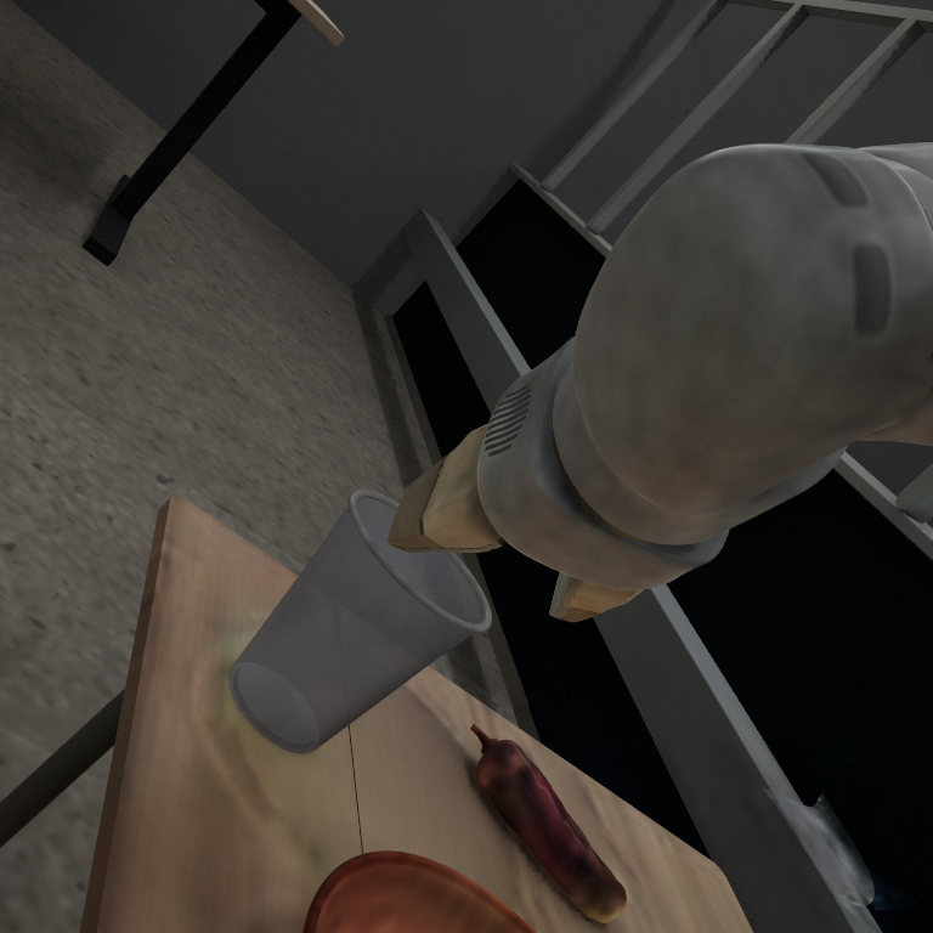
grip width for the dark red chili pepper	0.04 m
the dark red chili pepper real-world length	0.15 m
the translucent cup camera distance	0.58 m
